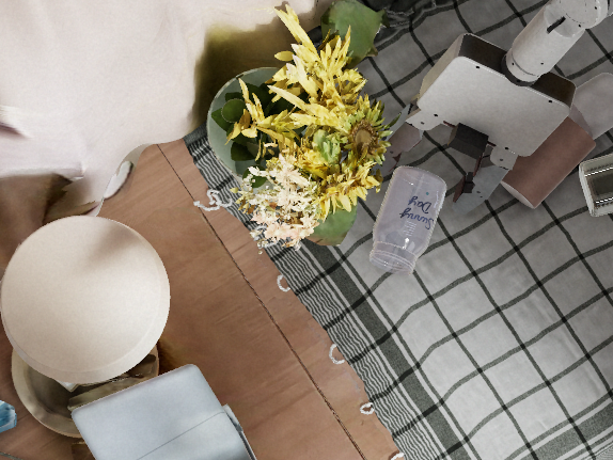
depth to pixel 128,324 ... 377 cm
the flower vase at 254,121 depth estimate ... 386 cm
range to the clear bottle at 408,201 ... 402 cm
the beige lamp at 97,310 z-depth ... 378 cm
